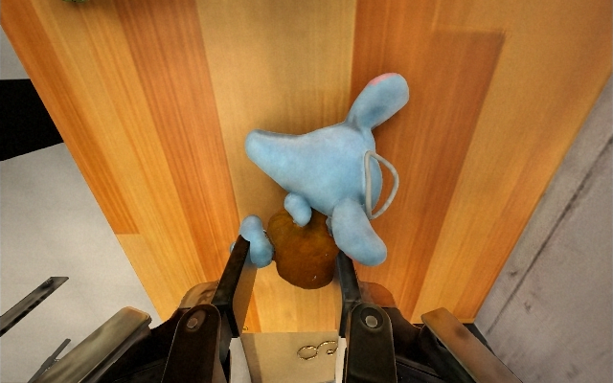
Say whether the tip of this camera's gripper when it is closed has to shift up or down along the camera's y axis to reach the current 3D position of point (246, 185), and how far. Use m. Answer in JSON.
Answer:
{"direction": "up", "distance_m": 0.030}

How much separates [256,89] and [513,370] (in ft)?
0.749

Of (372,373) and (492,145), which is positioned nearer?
(372,373)

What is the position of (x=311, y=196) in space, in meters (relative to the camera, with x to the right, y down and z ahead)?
(0.002, 0.002, 0.084)

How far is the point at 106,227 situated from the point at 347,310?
3.568 ft

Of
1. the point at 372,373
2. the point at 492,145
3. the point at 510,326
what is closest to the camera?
the point at 372,373

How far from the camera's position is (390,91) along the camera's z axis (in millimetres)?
77

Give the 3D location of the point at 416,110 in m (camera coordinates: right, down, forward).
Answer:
(0.050, -0.037, 0.102)

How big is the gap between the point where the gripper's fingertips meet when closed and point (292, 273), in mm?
23

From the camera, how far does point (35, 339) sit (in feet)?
3.896

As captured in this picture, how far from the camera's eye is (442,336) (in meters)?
0.058

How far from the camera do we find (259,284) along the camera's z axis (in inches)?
6.16

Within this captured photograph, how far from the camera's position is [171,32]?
0.087 m

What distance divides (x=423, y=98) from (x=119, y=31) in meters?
0.127

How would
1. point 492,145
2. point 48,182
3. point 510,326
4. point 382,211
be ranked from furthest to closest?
point 48,182
point 510,326
point 492,145
point 382,211

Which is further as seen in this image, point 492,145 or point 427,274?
point 427,274

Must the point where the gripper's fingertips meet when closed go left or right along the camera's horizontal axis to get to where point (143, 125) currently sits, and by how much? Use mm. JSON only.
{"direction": "left", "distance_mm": 70}

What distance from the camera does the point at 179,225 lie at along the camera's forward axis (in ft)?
0.431

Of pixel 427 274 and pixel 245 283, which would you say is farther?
pixel 427 274

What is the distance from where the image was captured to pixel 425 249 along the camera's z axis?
0.467ft

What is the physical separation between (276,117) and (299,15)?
39 millimetres

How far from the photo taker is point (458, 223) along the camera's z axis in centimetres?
13.3

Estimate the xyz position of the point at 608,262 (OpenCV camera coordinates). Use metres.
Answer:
(0.133, 0.032, 0.099)

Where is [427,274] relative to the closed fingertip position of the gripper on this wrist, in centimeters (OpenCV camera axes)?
(9.0, 3.0, 4.1)

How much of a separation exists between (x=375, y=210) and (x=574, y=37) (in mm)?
106

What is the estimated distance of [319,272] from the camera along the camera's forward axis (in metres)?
0.090

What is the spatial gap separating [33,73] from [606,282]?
0.264m
